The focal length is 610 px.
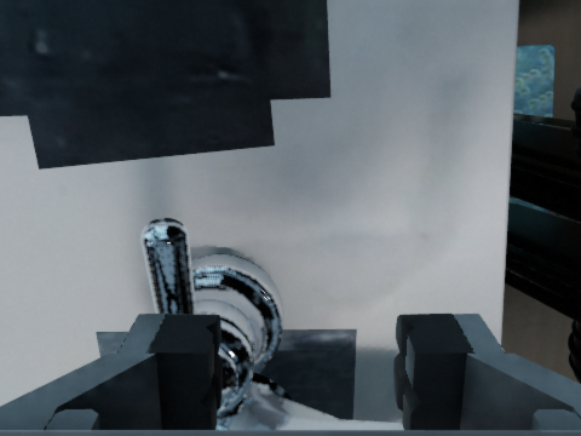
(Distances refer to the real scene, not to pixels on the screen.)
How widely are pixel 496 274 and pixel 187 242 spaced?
0.507 feet

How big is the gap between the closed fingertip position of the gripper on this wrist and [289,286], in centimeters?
15.6

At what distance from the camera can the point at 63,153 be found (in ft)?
0.840

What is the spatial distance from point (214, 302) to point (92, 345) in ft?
0.262

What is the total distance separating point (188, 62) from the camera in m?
0.245

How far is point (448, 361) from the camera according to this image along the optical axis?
0.098 meters

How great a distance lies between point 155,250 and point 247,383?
7.9 centimetres

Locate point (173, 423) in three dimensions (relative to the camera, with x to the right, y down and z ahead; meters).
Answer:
(-0.019, 0.034, 0.101)

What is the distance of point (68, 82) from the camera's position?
0.247 meters

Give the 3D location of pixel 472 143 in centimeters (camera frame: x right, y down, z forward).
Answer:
(7.5, -3.1, 25.4)

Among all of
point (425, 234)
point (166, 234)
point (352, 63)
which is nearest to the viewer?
point (166, 234)

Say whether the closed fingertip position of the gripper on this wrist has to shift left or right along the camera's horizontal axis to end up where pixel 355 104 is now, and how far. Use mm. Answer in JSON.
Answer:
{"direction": "right", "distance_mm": 23}

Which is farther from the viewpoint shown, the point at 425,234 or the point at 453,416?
the point at 425,234

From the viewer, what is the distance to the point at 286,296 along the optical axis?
275mm

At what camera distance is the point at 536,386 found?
86mm

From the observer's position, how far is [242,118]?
0.823 ft

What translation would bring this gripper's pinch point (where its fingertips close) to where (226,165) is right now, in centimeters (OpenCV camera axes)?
(-3.0, -4.6, 14.0)

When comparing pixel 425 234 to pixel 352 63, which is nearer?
pixel 352 63

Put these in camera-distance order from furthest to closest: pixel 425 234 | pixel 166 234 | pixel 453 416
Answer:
pixel 425 234, pixel 166 234, pixel 453 416

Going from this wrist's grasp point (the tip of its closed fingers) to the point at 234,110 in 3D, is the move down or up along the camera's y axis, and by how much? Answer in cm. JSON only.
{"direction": "up", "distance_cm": 6.8}

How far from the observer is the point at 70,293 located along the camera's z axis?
10.84 inches

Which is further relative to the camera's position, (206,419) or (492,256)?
(492,256)

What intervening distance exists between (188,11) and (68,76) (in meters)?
0.055

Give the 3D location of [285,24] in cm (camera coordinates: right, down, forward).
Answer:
(-0.2, -7.5, 24.0)

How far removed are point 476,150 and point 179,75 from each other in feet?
0.410

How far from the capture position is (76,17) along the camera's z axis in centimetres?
24.0
